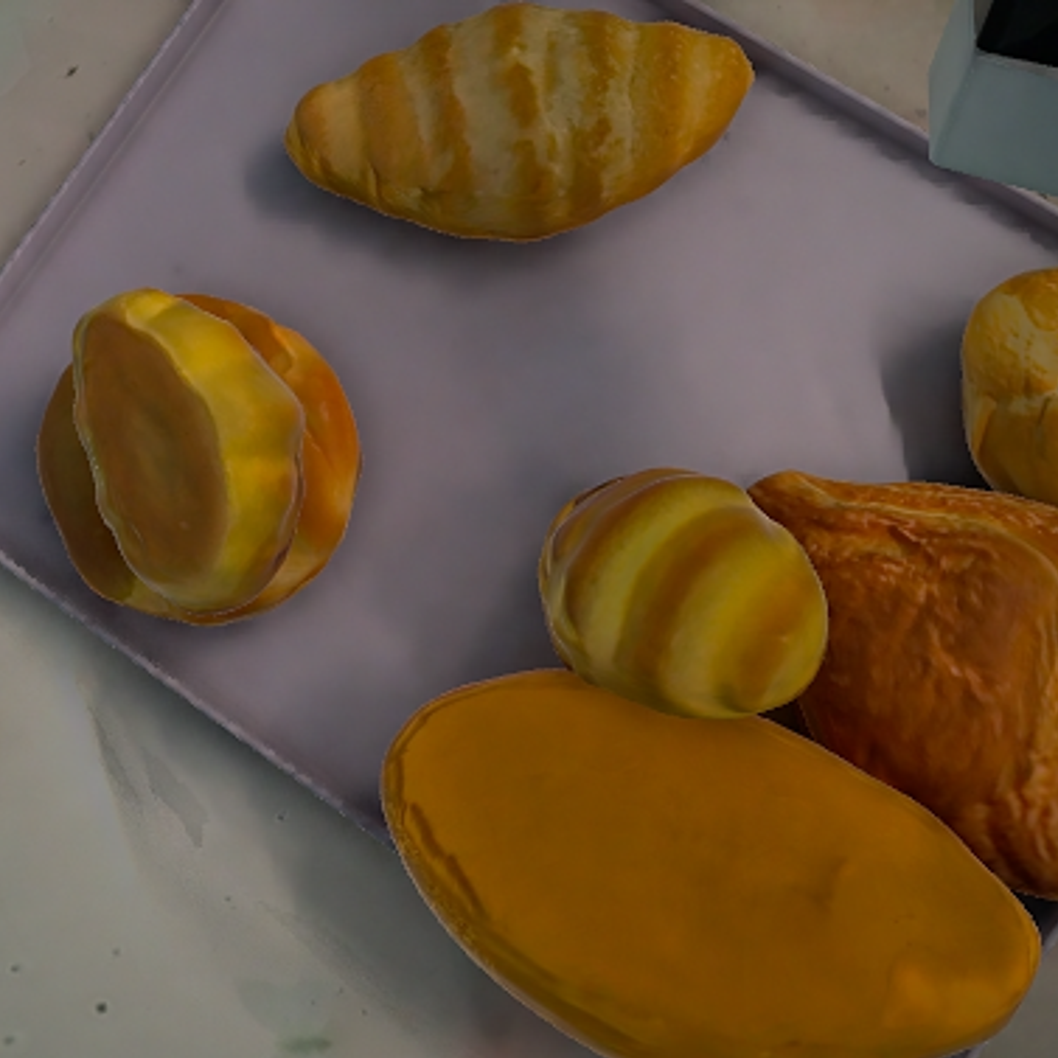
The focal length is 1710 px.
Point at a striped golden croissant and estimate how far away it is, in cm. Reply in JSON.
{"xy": [534, 138], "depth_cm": 50.4}
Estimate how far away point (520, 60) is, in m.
0.503
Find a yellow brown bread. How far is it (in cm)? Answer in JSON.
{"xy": [228, 500], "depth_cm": 48.3}
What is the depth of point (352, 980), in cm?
52.2
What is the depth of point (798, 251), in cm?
53.0
